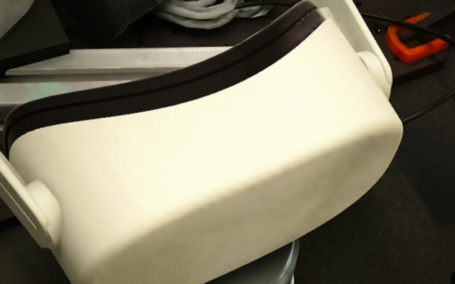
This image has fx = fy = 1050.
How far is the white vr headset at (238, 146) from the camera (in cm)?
48.5
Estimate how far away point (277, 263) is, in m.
0.542
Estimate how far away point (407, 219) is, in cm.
62.9
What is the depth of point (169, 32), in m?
0.676
